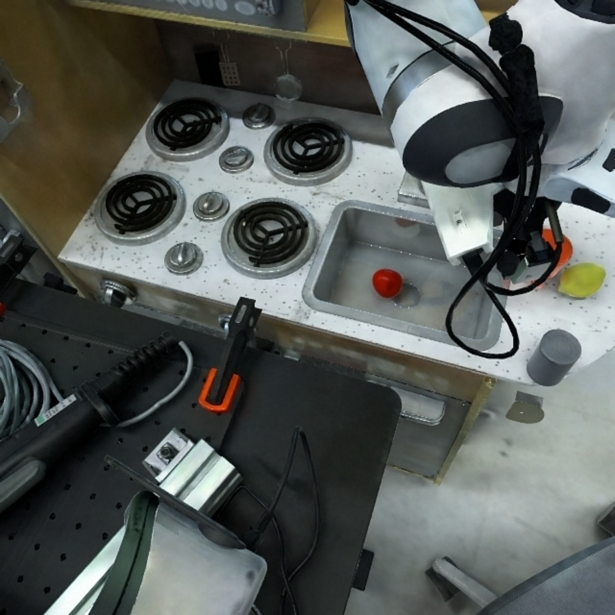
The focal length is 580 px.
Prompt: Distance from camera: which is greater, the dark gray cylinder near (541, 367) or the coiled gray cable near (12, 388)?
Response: the dark gray cylinder

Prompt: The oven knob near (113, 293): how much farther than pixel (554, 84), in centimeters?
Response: Roughly 45.0 centimetres.

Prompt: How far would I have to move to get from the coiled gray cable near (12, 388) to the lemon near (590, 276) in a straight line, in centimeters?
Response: Around 64.0 centimetres, point to point.

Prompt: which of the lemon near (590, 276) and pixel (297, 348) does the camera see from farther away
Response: Pixel (297, 348) is deeper.

